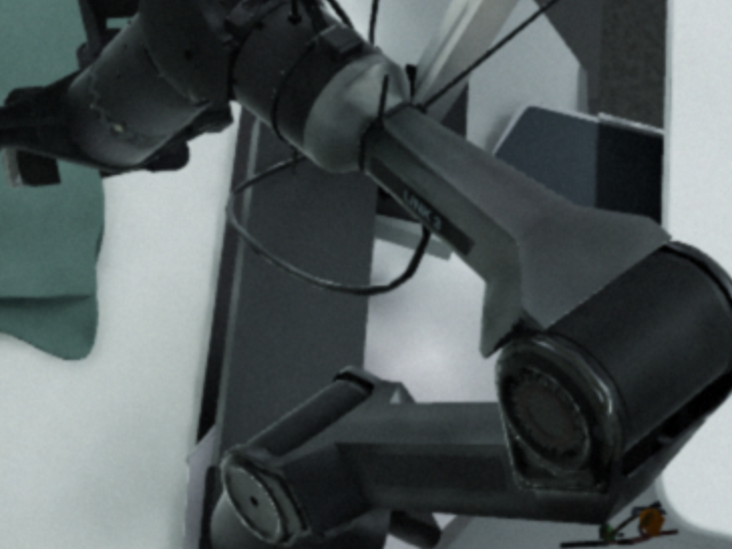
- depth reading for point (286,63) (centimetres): 74.7
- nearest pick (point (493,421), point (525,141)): point (493,421)
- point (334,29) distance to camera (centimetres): 74.3
